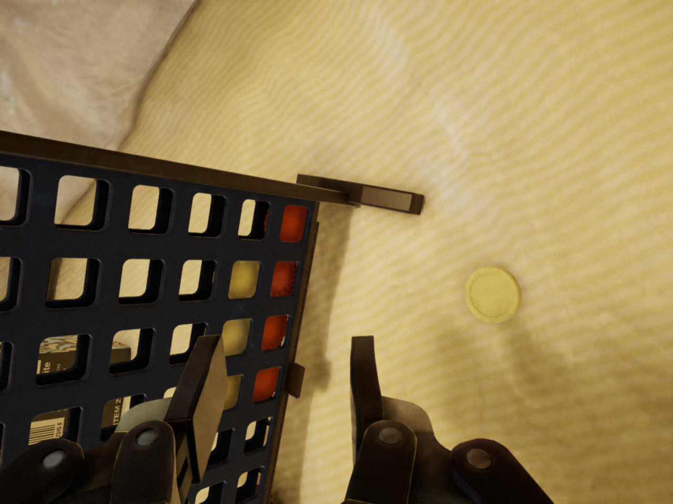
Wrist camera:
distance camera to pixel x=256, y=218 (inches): 12.1
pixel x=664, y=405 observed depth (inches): 9.2
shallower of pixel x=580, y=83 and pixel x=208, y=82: pixel x=580, y=83
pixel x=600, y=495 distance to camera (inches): 10.1
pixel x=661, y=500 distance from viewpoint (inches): 9.4
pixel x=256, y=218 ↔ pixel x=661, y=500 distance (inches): 9.9
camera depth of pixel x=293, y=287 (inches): 13.1
